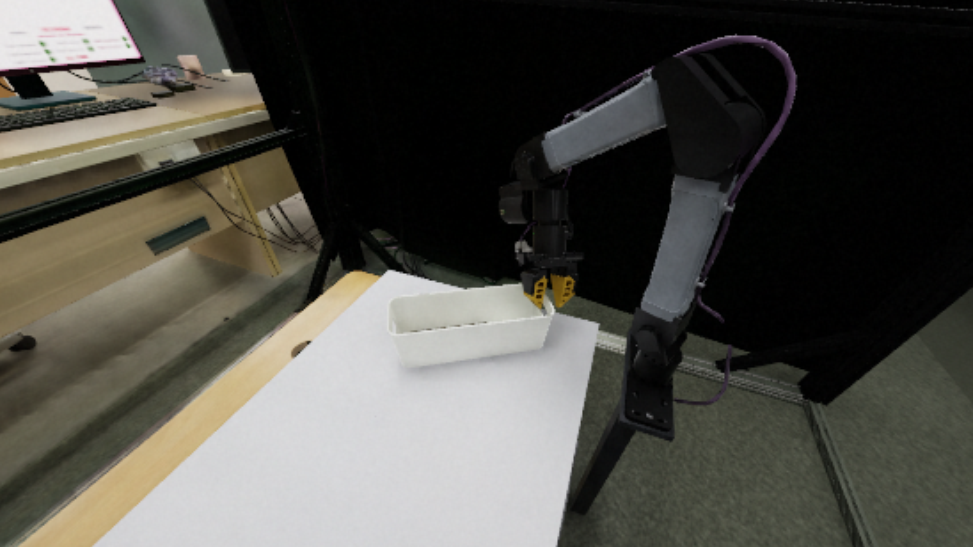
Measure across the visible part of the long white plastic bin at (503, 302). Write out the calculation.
Actual size ≈ 12.5 cm
Opposite edges: (467, 289), (474, 358)
Size in pixels = √((474 - 467)² + (358 - 289)²) = 69 px
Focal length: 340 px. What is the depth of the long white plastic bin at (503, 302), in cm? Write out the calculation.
Distance = focal length · actual size / size in pixels = 340 · 12.5 / 69 = 61.6 cm
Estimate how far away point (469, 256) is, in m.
1.712
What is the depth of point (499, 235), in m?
1.564
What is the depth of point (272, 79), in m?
1.205
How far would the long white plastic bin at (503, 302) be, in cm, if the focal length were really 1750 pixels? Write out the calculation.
Distance = focal length · actual size / size in pixels = 1750 · 12.5 / 69 = 317.0 cm
